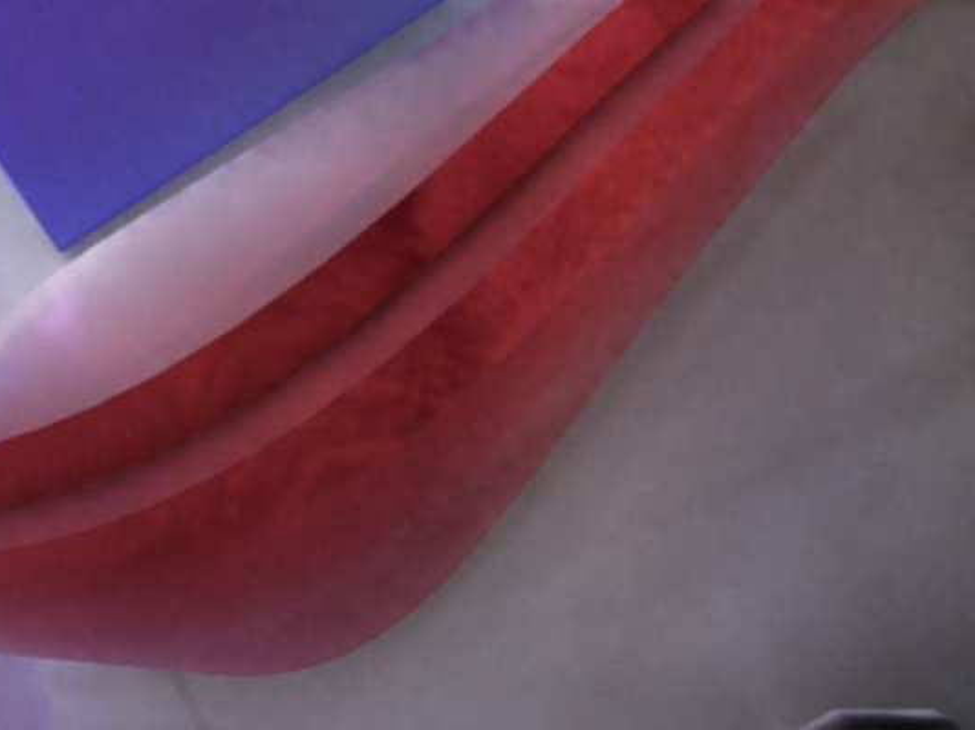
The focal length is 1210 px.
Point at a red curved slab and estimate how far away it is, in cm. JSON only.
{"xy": [79, 472], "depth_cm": 27.5}
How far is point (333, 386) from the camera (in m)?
0.257
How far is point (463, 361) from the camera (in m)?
0.264
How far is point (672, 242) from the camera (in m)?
0.358
